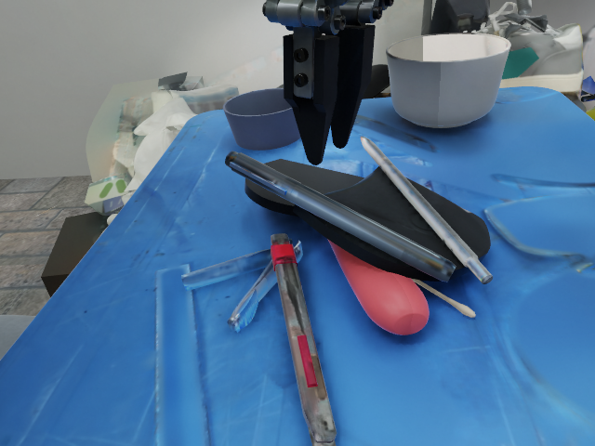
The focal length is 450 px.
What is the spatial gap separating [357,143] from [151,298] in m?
0.239

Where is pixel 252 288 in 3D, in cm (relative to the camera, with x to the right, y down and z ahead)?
(-2.5, 3.6, 24.3)

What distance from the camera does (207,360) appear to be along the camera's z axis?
0.720 feet

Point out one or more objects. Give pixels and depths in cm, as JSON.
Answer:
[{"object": "white container", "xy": [452, 88], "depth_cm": 38.2}, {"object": "slender silver-grey rod", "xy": [407, 190], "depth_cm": 27.7}, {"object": "transparent grey pen", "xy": [420, 259], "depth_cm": 21.4}, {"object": "nail clippers", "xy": [263, 284], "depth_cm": 25.0}, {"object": "coral-pink tool handle", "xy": [389, 307], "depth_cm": 20.5}]

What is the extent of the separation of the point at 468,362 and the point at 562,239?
4.62 inches

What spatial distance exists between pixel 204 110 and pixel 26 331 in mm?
917

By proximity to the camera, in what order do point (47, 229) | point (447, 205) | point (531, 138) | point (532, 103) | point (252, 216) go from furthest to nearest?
point (47, 229), point (532, 103), point (531, 138), point (252, 216), point (447, 205)

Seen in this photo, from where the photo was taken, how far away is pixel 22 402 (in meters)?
0.211

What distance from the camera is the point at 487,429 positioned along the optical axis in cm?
17.6

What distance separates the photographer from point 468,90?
38.3 cm

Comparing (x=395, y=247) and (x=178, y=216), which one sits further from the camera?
(x=178, y=216)

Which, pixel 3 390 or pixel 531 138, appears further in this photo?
pixel 531 138

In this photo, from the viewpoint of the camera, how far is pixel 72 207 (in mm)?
1381

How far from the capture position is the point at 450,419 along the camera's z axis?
0.593 ft

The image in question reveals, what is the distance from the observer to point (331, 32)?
177 mm

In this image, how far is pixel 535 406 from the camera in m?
0.181

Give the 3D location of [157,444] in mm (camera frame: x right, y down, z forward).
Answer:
(-58, 92, 186)

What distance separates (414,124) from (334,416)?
321mm
